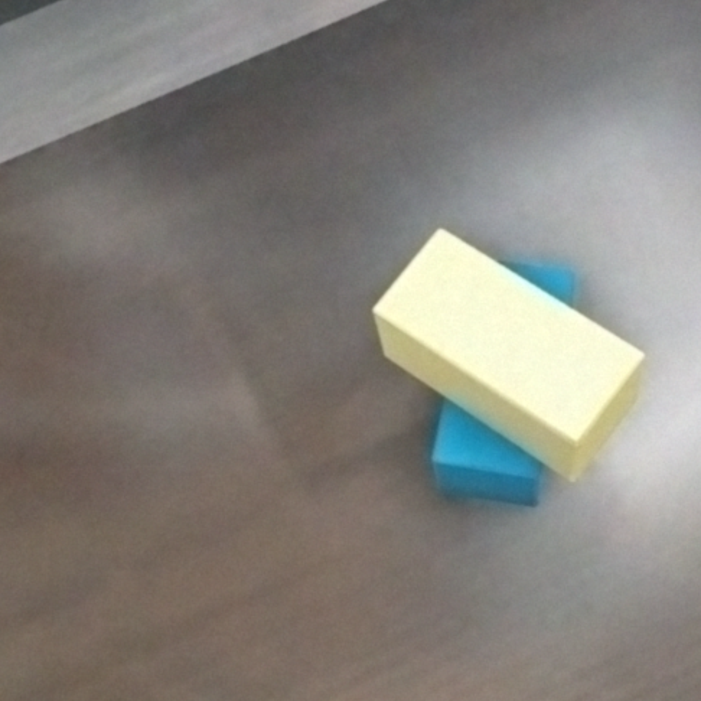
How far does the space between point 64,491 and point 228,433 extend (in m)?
0.050

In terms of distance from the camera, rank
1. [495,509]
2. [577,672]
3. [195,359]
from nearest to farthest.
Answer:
[577,672] < [495,509] < [195,359]

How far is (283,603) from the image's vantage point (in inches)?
13.25

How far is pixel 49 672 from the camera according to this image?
0.338 metres

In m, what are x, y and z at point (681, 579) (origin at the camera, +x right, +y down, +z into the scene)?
(0.086, 0.060, 0.325)

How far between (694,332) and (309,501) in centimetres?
11.8

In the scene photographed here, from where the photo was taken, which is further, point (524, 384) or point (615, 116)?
point (615, 116)

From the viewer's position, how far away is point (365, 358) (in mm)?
363

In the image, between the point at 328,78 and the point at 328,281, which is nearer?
the point at 328,281

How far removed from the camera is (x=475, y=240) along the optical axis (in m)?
0.373

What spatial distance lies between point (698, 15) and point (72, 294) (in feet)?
0.693

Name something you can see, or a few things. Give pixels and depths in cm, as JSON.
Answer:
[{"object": "blue block", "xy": [463, 472], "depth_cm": 32.1}, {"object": "yellow block", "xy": [571, 380], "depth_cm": 29.3}]

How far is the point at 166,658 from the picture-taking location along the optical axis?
1.099 ft

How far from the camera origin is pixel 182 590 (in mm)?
342

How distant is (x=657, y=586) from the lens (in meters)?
0.325

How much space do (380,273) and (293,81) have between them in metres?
0.075

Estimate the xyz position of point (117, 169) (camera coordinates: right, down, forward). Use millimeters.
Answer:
(-74, -57, 401)

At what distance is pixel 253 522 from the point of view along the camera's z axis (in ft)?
1.139
